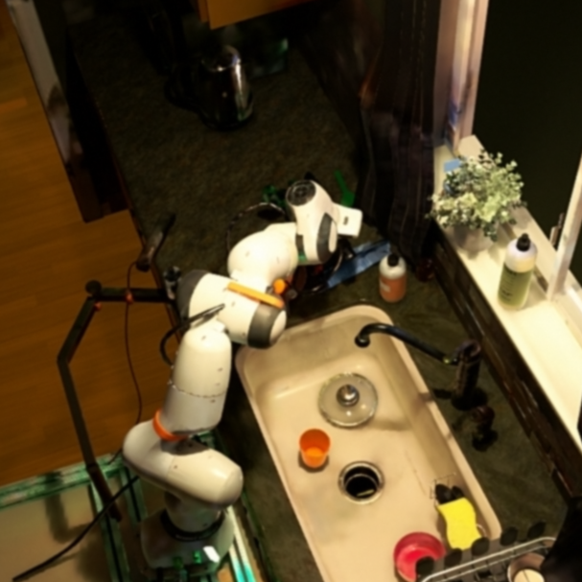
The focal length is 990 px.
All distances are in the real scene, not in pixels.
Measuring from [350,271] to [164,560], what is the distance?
33.99 inches

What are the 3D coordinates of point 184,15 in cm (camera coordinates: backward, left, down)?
(-271.0, 29.1, -75.2)

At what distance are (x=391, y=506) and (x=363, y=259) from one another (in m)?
0.624

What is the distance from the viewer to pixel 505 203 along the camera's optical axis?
82.23 inches

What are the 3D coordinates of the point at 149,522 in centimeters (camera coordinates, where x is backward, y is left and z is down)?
(-213.6, 30.8, 50.2)

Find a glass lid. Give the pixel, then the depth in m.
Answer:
(345, 401), 2.521 m

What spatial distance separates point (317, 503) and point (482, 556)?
0.484m

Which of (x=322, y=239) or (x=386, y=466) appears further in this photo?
(x=386, y=466)

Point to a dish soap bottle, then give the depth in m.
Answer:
[509, 292], 2.056 m

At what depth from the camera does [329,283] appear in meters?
2.506

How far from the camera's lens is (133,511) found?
2243 mm

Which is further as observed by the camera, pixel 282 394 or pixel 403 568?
pixel 282 394

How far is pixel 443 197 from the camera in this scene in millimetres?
2110

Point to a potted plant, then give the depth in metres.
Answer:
(484, 195), 2.124 metres

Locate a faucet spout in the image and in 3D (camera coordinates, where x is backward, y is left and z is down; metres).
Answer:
(390,330), at (-2.113, -0.213, 0.084)

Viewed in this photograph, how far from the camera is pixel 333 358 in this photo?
259.7 centimetres

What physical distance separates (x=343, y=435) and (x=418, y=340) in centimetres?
47.4

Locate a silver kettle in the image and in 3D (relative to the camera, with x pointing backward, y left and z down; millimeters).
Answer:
(218, 92), at (-2762, 203, -553)

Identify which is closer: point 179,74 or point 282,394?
point 282,394

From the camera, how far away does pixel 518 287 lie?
2035mm

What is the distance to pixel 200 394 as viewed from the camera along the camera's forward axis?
179.8 cm

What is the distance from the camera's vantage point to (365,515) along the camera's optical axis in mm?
2384
